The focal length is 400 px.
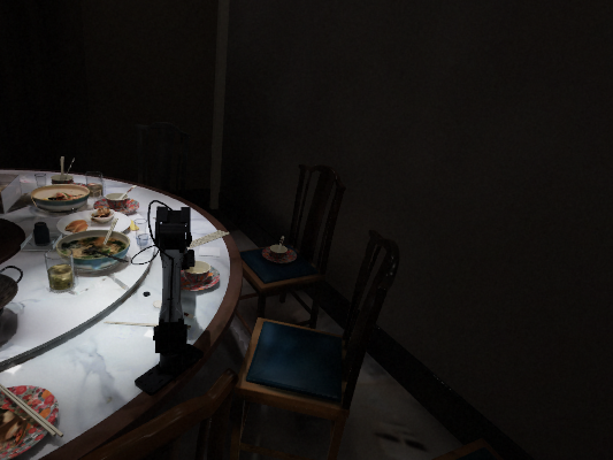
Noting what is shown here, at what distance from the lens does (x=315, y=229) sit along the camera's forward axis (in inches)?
94.61

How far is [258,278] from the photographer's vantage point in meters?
2.212

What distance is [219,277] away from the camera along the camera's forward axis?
1.547 meters

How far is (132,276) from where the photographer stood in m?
1.451

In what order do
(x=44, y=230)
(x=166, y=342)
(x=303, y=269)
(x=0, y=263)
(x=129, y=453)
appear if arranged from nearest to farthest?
(x=129, y=453)
(x=166, y=342)
(x=0, y=263)
(x=44, y=230)
(x=303, y=269)

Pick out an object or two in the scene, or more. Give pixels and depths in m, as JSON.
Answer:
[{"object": "wooden chair", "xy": [319, 376], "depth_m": 1.559}, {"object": "large serving bowl", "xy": [58, 207], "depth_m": 1.803}, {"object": "red floral bowl", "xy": [197, 277], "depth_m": 1.482}]

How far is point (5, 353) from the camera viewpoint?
102.7cm

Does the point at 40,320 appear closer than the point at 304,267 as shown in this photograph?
Yes

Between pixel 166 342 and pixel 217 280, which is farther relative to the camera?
pixel 217 280

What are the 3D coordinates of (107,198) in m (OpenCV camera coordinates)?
(-0.975, -0.155, 1.917)

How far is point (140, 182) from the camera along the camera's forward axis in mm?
3094

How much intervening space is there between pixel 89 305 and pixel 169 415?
78.8 cm

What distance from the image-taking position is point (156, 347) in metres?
1.047

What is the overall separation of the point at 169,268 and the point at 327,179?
4.731 ft

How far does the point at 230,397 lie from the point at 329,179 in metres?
1.669

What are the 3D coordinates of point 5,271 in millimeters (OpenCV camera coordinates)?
(-1061, 148, 1360)

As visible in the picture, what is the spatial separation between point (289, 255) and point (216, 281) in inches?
38.17

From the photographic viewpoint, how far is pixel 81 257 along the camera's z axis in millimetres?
1417
